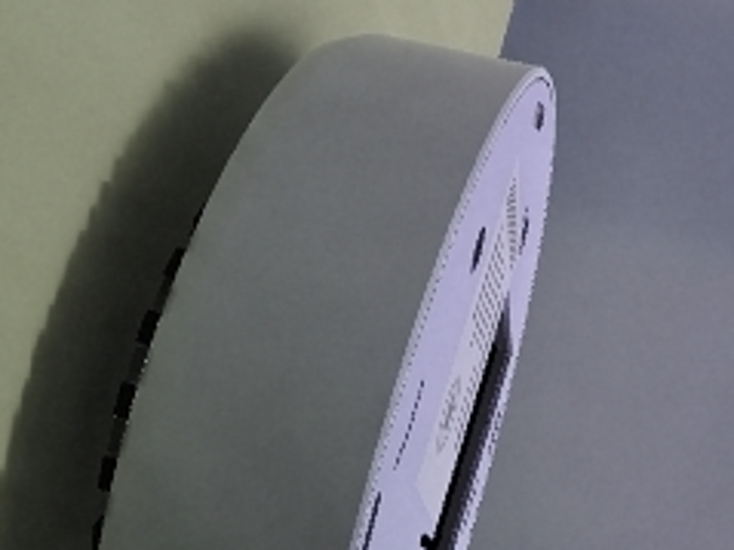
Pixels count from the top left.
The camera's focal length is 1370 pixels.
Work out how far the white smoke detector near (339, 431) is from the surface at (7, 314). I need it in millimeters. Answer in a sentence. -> My estimate is 32 mm.
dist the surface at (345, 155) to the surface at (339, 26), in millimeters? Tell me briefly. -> 73 mm
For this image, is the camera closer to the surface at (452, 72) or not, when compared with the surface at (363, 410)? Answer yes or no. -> no
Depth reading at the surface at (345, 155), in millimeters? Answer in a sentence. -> That's 137 mm.
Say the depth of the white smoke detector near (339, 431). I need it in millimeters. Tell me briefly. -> Somewhere near 124 mm.
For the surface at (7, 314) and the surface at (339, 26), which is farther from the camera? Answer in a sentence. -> That's the surface at (339, 26).
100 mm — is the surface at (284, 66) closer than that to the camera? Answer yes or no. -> no
